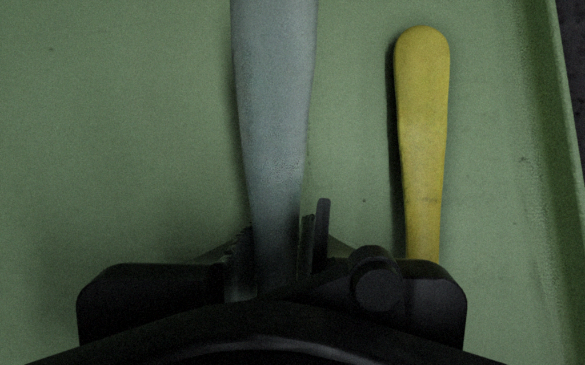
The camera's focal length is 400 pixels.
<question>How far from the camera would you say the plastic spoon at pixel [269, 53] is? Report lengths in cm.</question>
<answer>About 10.3 centimetres from the camera.</answer>
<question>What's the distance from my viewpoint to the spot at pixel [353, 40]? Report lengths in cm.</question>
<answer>Roughly 17.9 centimetres from the viewpoint.</answer>
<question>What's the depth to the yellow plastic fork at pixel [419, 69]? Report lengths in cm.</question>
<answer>I'd estimate 16.3 centimetres.</answer>
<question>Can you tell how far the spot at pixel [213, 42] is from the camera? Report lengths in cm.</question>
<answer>I'd say 18.4 centimetres.</answer>
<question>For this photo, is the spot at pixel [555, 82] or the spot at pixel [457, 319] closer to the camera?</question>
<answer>That would be the spot at pixel [457, 319].</answer>
